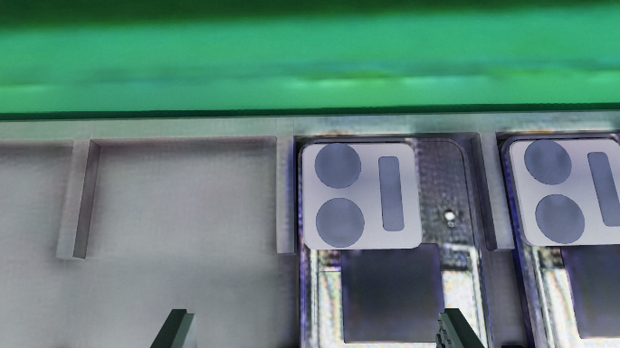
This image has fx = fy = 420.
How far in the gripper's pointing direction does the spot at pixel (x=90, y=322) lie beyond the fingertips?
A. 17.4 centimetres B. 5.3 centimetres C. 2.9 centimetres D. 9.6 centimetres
C.
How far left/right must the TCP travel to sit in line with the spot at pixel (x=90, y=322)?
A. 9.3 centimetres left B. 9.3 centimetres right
A.
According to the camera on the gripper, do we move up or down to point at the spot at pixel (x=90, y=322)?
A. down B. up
A.
